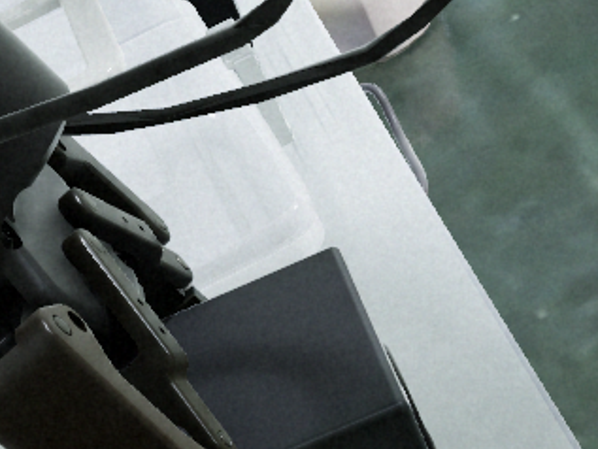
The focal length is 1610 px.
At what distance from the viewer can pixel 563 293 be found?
143.2cm

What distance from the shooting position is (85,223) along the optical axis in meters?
0.411

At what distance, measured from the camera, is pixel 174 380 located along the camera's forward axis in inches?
14.88

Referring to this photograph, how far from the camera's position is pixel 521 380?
1.909 ft

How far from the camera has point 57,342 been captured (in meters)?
0.336

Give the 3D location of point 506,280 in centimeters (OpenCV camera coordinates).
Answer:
(19.1, 5.1, 148.4)

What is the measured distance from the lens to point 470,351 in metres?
0.608

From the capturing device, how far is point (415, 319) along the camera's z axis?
640 mm

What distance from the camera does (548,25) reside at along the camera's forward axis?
1868 millimetres

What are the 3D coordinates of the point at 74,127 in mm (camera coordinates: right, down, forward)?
(-60, -26, 437)

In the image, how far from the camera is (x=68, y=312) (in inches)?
13.94
